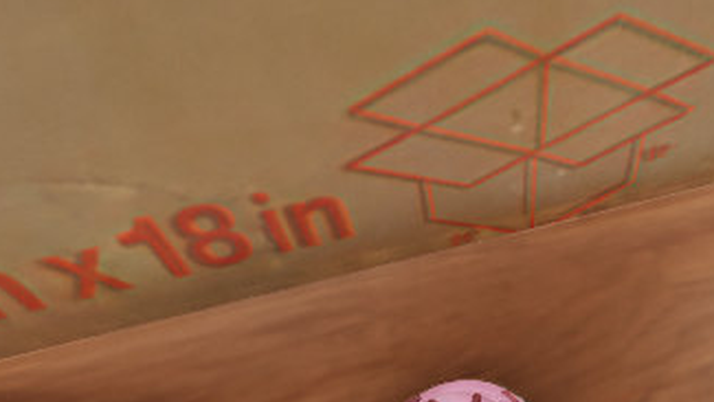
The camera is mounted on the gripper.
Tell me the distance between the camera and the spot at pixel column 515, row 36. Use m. 0.173 metres
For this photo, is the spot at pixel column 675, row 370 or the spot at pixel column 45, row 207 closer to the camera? The spot at pixel column 675, row 370
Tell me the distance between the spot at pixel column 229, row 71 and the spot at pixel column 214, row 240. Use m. 0.072 metres
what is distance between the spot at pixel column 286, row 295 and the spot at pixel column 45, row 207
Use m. 0.085 metres
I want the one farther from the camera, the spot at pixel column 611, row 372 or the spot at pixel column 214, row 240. The spot at pixel column 214, row 240
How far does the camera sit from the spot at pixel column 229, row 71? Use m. 0.176 metres
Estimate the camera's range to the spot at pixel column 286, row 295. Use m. 0.191 metres
